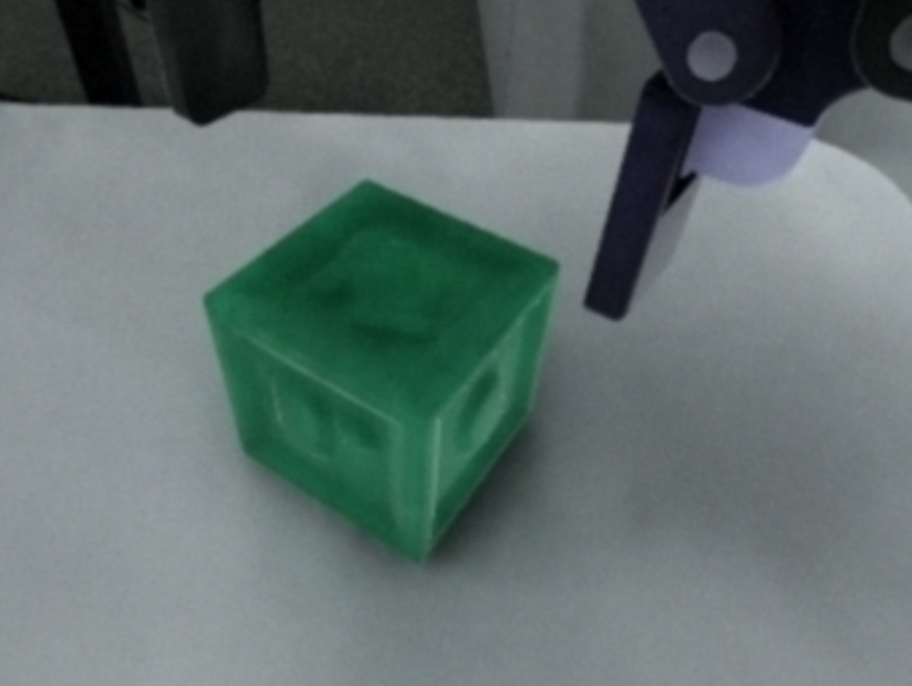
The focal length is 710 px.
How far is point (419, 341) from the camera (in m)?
0.139
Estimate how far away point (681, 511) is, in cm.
17.5
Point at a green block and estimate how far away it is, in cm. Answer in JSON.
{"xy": [430, 374], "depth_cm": 13.1}
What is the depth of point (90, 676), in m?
0.141
